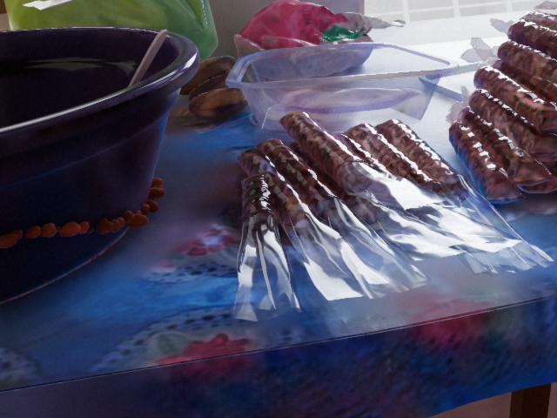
Tell me: point <546, 390> or point <130, 215>, which is nearer the camera? -> point <130, 215>
Tell me: point <530, 68> or the filled bag seen at <365, 243>, which is nearer the camera? -> filled bag seen at <365, 243>
Tell me: point <317, 178> or the white plastic spoon seen at <143, 64>, which is nearer the camera? -> white plastic spoon seen at <143, 64>
